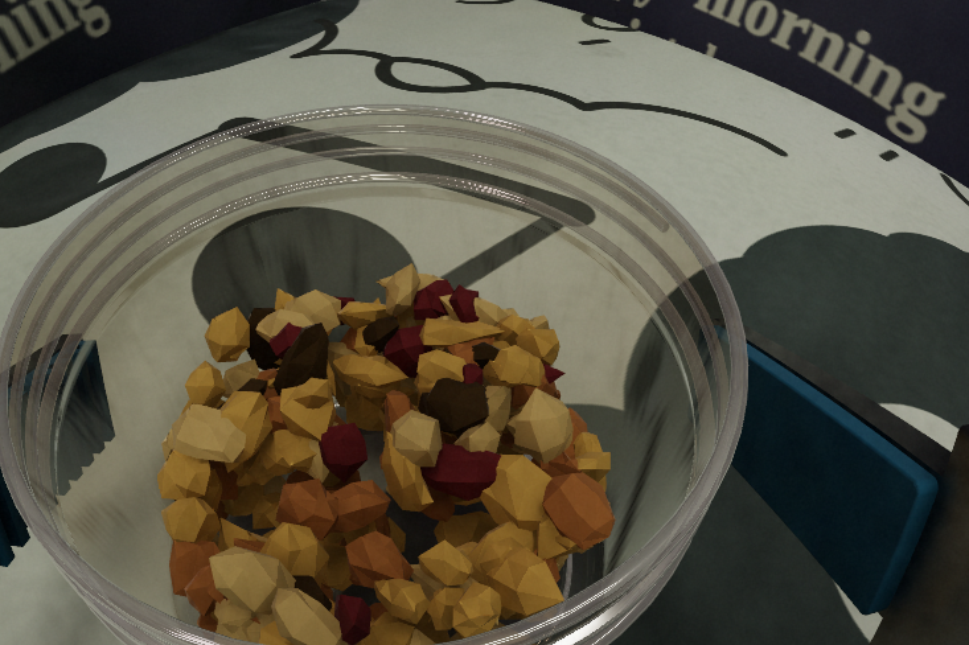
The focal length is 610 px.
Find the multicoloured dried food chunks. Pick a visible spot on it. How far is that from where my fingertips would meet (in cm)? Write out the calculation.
Where the fingertips would meet: at (397, 380), depth: about 8.7 cm
Multicoloured dried food chunks: at (443, 467), depth: about 7.8 cm
Forward = object depth - fingertip depth = 7.8 - 8.7 = -0.9 cm
Right of the fingertips: about 0.6 cm
Down from the fingertips: about 1.1 cm
Distance = sqrt(forward^2 + right^2 + down^2) = sqrt((-0.9)^2 + 0.6^2 + 1.1^2) = 1.5 cm
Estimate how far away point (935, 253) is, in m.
0.17
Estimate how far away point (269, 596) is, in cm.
6.3
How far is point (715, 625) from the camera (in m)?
0.09
